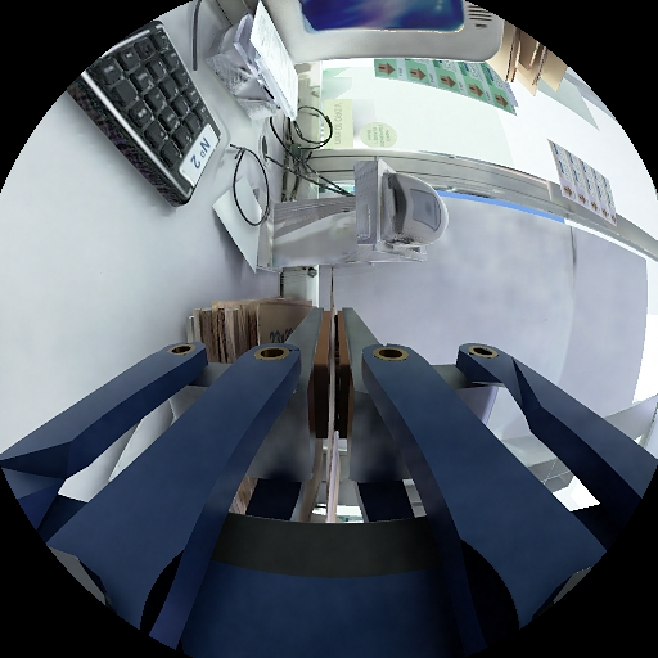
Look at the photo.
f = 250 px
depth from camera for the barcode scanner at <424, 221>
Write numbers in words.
twenty centimetres
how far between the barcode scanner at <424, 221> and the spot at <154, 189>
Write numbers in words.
twenty-two centimetres
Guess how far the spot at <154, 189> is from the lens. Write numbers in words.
twelve centimetres
